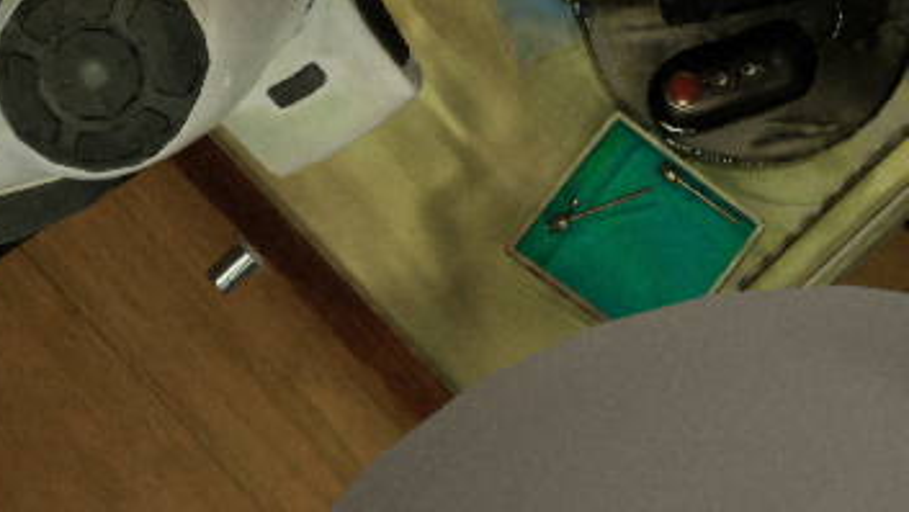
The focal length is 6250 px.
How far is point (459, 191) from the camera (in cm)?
239.3
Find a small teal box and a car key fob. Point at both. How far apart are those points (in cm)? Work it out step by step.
Small teal box: at (678, 266), depth ≈ 238.3 cm
Car key fob: at (693, 106), depth ≈ 237.1 cm
Difference across the image ≈ 6.1 cm
Depth difference = 238.3 - 237.1 = 1.2 cm
Straight-line distance = √(difference across the image² + depth difference²) = √(6.1² + 1.2²) = 6.2 cm
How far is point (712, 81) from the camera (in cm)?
237.2
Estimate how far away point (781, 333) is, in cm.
83.3
